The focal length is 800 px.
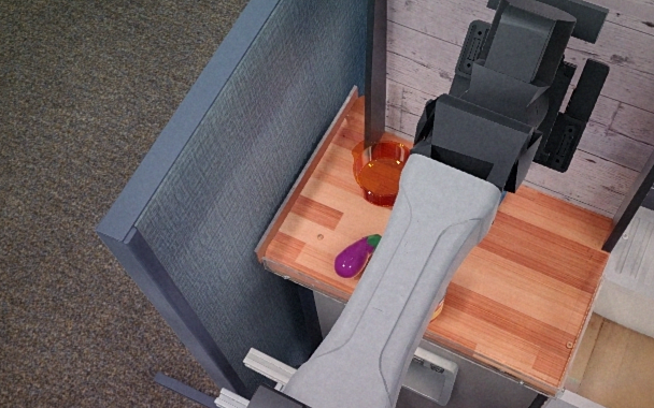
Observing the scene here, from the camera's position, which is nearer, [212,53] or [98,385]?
[98,385]

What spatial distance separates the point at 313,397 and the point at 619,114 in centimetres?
54.2

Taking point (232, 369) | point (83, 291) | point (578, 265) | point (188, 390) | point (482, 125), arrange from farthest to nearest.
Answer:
point (83, 291) → point (188, 390) → point (232, 369) → point (578, 265) → point (482, 125)

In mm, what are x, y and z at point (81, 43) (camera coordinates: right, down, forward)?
(-572, -375, 1882)

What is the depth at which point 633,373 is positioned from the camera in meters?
1.021

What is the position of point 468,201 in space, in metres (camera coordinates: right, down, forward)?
(0.090, -0.002, 0.506)

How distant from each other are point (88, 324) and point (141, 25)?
0.743m

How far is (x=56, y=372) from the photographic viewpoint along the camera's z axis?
1.508 m

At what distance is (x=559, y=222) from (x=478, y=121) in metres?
0.525

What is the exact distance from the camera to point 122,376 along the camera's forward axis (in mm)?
1497

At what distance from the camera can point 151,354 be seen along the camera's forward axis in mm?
1513

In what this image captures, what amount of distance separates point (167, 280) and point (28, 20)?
51.21 inches

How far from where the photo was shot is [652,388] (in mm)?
1009

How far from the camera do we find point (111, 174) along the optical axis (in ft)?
5.603

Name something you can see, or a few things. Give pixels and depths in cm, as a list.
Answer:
- purple toy eggplant [355,253]: 97.2 cm

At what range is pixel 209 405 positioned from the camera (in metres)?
1.443

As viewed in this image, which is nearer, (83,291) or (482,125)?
(482,125)

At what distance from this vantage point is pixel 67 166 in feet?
5.652
